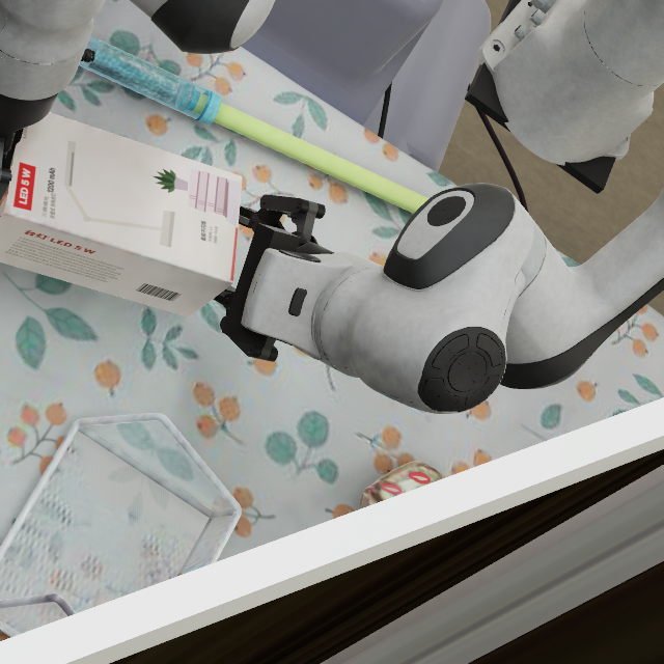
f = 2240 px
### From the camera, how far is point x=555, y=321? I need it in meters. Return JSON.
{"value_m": 1.70}

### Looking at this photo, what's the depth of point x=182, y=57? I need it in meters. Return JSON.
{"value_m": 2.08}

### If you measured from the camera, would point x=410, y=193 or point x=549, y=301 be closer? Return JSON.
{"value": "point x=549, y=301"}

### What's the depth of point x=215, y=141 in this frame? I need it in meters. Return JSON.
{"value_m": 2.06}

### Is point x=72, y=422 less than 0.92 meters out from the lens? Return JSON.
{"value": false}

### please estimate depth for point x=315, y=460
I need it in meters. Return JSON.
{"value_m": 1.98}

